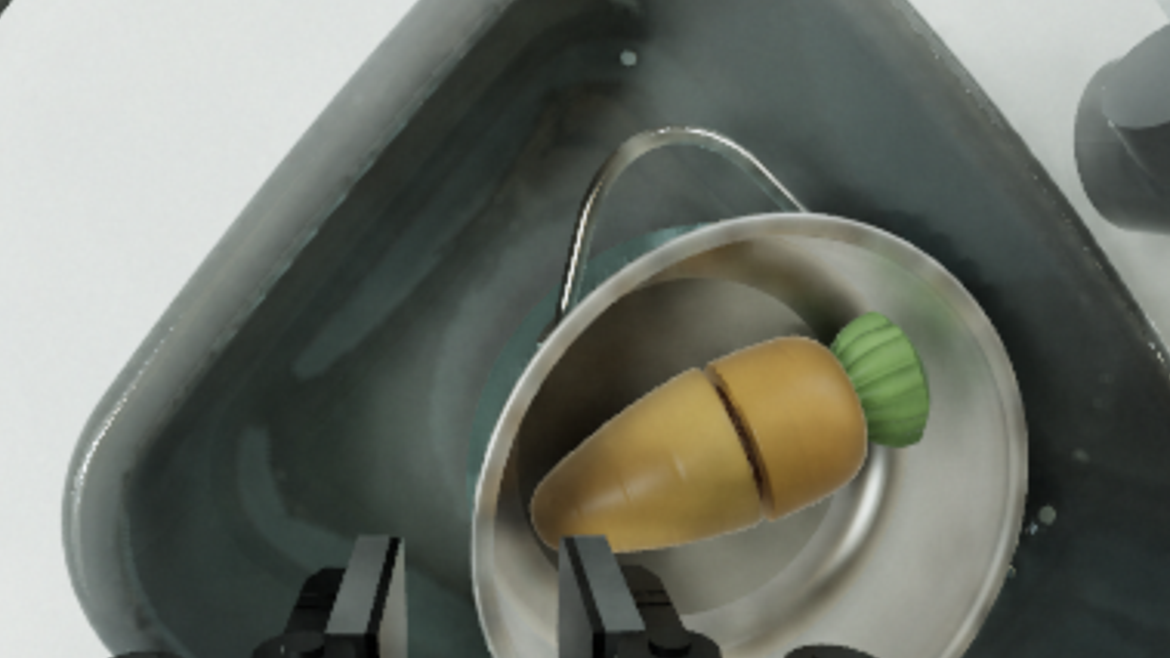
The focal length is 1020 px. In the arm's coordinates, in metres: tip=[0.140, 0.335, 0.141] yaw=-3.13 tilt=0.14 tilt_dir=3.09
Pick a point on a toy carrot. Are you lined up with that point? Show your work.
Toy carrot: pixel (637, 474)
Spot straight below the gripper: (426, 456)
Offset right in the image ≈ 0.039 m
Offset up in the image ≈ 0.004 m
Image right, in the arm's axes = (cos(yaw), sin(yaw)) = (cos(-3.13), sin(-3.13)) = (-1.000, -0.012)
Image up, in the arm's axes = (-sin(yaw), cos(yaw)) = (0.012, -1.000)
Move = offset right * image right + offset up * image up = 0.039 * (-1.000, -0.012) + 0.004 * (0.012, -1.000) = (-0.039, -0.004) m
Goal = tip + move = (0.140, 0.335) + (-0.039, -0.004) = (0.101, 0.331) m
Length of the move = sqrt((-0.039)^2 + (-0.004)^2) = 0.039 m
Lined up (within 0.02 m)? 0.039 >= 0.02, so no
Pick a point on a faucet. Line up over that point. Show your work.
Faucet: pixel (1165, 143)
Spot straight below the gripper: (426, 456)
Offset right in the image ≈ 0.117 m
Offset up in the image ≈ 0.077 m
Image right, in the arm's axes = (cos(yaw), sin(yaw)) = (cos(-3.13), sin(-3.13)) = (-1.000, -0.012)
Image up, in the arm's axes = (-sin(yaw), cos(yaw)) = (0.012, -1.000)
Move = offset right * image right + offset up * image up = 0.117 * (-1.000, -0.012) + 0.077 * (0.012, -1.000) = (-0.116, -0.078) m
Goal = tip + move = (0.140, 0.335) + (-0.116, -0.078) = (0.024, 0.257) m
Length of the move = sqrt((-0.116)^2 + (-0.078)^2) = 0.140 m
Lined up already (within 0.02 m)? 0.140 >= 0.02, so no
